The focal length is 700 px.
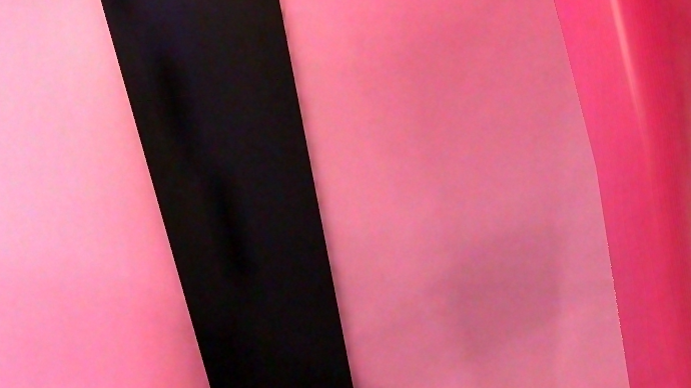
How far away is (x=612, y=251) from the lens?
0.076 m

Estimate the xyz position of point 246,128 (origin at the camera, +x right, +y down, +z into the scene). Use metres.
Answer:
(-0.010, -0.007, 0.070)

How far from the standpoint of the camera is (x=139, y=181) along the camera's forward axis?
0.244ft

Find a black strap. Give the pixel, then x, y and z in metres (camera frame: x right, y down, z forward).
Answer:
(256, 307), at (-0.010, 0.013, 0.077)

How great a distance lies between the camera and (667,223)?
7.6 cm

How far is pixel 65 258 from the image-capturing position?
0.078 m

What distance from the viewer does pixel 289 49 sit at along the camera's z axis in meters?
0.070

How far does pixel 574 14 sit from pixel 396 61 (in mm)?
18

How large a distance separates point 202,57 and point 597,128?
0.040m

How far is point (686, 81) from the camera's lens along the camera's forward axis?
7.7 centimetres

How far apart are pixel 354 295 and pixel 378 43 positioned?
28 mm

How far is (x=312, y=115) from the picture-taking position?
7.2 cm

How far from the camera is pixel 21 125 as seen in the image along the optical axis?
0.073 m

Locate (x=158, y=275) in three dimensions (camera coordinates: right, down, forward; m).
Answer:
(-0.021, 0.009, 0.078)
